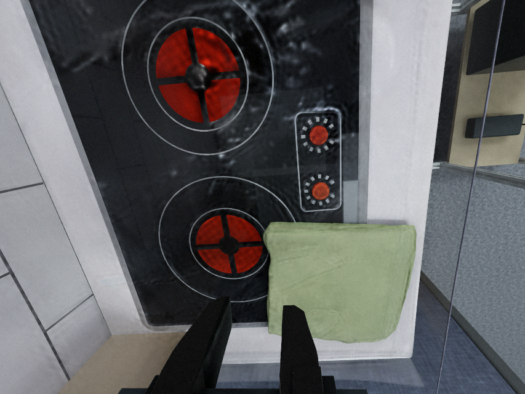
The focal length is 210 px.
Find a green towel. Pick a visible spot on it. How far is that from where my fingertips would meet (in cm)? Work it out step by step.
Where the fingertips would meet: at (258, 318), depth ≈ 12.2 cm
Green towel: at (368, 285), depth ≈ 15.6 cm
Ahead = object depth - fingertip depth = 15.6 - 12.2 = 3.4 cm
Right of the fingertips ≈ 7.8 cm
Down from the fingertips ≈ -0.4 cm
Straight-line distance = √(ahead² + right² + down²) = √(3.4² + 7.8² + (-0.4)²) = 8.5 cm
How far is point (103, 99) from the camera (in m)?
0.128
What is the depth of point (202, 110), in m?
0.129
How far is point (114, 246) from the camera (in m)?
0.159
